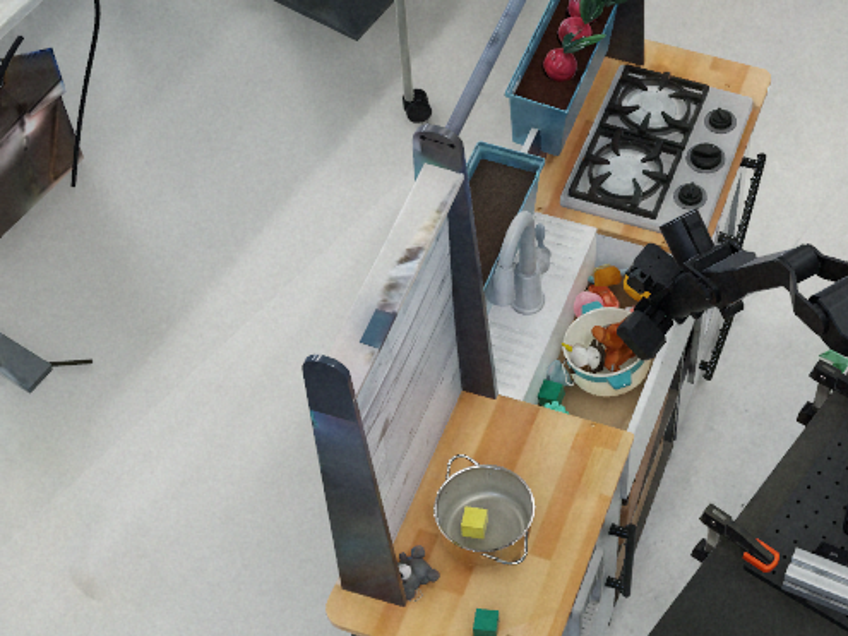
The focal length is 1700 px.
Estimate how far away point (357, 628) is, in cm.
214.4
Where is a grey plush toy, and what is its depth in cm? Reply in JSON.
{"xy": [417, 566], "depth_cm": 216.0}
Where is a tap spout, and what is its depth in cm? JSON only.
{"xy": [506, 288], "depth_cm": 224.4}
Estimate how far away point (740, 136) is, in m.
2.59
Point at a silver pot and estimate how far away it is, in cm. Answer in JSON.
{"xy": [506, 498], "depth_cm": 224.2}
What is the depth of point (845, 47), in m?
3.49
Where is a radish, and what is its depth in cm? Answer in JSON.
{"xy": [561, 59], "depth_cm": 244.9}
